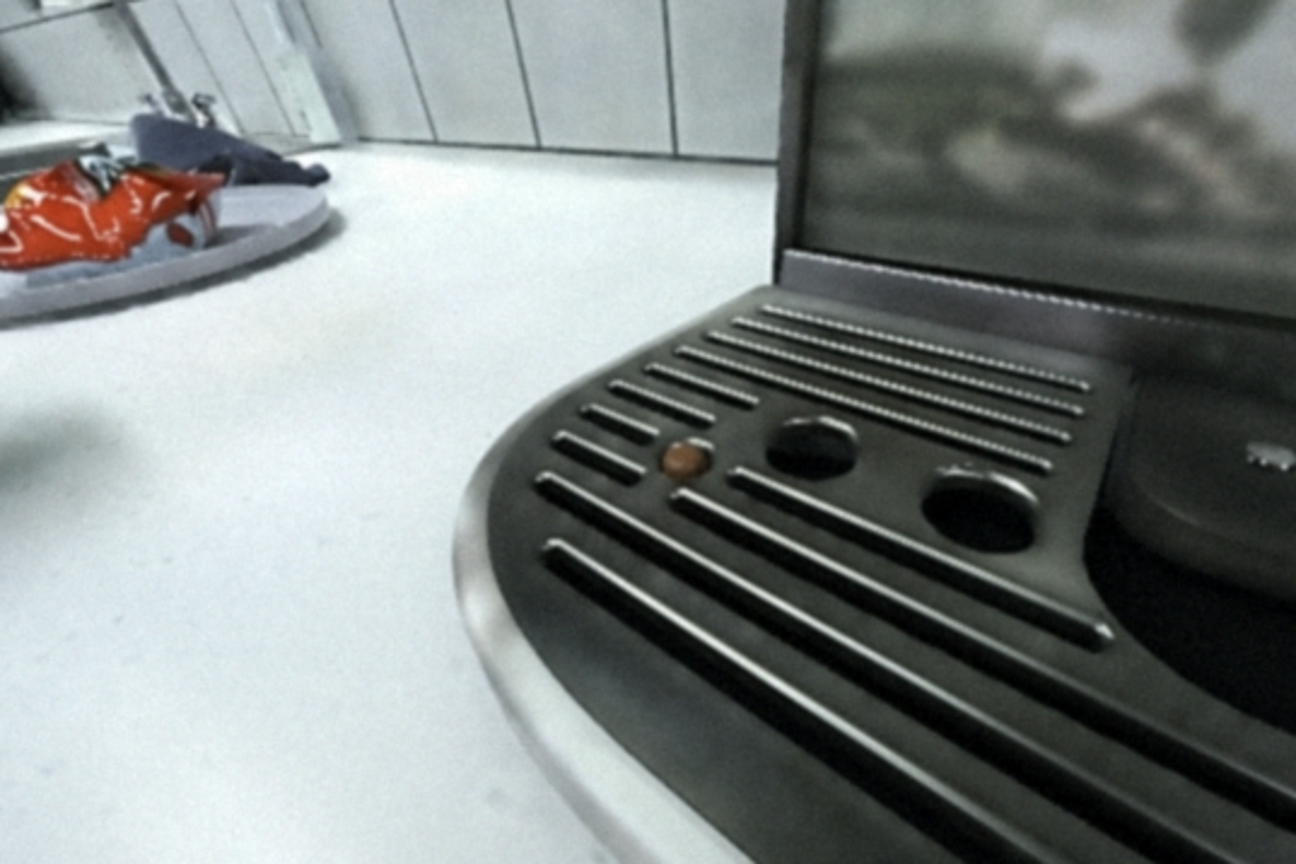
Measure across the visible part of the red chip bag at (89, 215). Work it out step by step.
Physical size ≈ 7.5 cm
Edge pixels: (89, 156), (89, 275)
Apparent size = 275 − 156 = 119 px
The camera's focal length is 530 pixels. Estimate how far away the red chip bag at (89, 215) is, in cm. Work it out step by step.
Distance from the camera = focal length × physical size ÷ apparent size = 530 × 7.5 ÷ 119 = 33.4 cm
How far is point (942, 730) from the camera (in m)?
0.07
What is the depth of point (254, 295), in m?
0.32
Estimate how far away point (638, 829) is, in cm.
5.7
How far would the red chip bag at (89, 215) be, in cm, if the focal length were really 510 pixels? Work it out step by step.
Distance from the camera = focal length × physical size ÷ apparent size = 510 × 7.5 ÷ 119 = 32.1 cm
